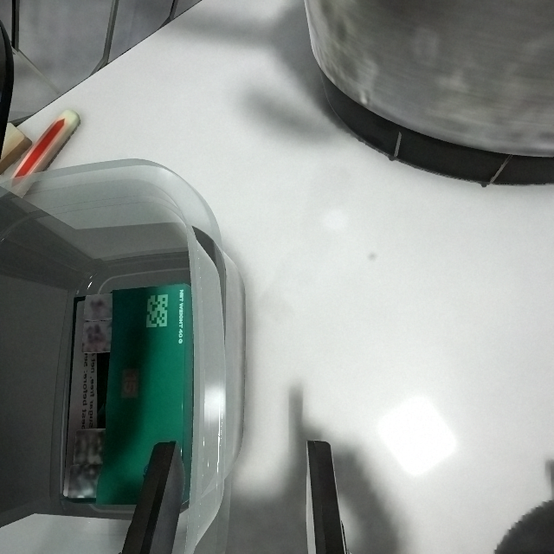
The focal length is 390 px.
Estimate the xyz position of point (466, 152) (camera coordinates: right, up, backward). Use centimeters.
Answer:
(9.9, 6.5, -20.2)

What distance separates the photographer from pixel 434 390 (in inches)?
8.06

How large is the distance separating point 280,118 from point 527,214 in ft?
0.539

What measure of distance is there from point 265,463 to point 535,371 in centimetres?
14.9

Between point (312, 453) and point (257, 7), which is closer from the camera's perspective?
point (312, 453)

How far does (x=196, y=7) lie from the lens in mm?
307

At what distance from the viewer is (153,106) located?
0.288m

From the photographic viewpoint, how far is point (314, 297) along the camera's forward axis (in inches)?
9.02

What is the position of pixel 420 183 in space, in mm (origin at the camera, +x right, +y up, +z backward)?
(87, 56, -236)

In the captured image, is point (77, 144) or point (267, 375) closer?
point (267, 375)

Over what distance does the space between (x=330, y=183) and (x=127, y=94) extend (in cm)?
17.5

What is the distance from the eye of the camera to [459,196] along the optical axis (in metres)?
0.229

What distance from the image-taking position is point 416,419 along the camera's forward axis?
0.203m

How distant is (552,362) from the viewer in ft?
0.650

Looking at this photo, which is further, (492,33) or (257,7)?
(257,7)

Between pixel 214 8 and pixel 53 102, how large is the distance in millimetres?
147

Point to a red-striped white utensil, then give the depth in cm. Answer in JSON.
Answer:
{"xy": [37, 162], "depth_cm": 28.3}

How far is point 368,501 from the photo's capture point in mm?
197
